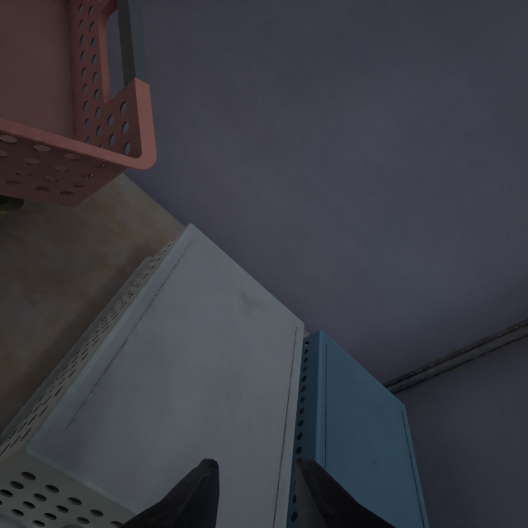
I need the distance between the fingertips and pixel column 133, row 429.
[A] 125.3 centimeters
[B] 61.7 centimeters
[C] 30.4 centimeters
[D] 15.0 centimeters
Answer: D
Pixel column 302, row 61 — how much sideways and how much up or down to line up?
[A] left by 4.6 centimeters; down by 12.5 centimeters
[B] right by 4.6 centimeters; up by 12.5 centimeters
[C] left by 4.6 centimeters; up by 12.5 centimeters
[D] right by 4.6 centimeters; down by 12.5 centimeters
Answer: B
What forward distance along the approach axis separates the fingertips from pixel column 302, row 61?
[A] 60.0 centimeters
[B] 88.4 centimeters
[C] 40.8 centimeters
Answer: C
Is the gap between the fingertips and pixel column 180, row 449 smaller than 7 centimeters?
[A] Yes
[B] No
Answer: B
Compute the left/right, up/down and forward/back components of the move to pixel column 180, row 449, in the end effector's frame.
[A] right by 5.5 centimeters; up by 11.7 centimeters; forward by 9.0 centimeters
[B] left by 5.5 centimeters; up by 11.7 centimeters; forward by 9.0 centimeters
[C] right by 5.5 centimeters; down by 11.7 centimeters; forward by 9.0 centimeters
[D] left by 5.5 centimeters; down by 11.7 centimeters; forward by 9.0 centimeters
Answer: D
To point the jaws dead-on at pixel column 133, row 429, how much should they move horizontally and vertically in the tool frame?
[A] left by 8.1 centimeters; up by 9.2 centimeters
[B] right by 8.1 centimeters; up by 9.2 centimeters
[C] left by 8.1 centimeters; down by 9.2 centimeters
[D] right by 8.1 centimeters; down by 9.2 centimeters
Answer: C
